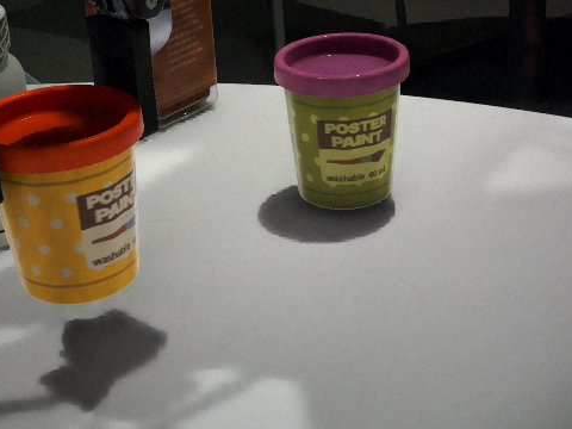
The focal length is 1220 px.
Operator: Estimate how far from the lens the spot at pixel column 104, row 43 is.
Robot: 14.7 inches, roughly.
Operator: Estimate how far from the lens the spot at pixel column 106, row 19 is.
Robot: 14.6 inches, roughly.
Operator: Estimate how far from the lens the spot at pixel column 117, row 54 is.
Robot: 14.6 inches, roughly.
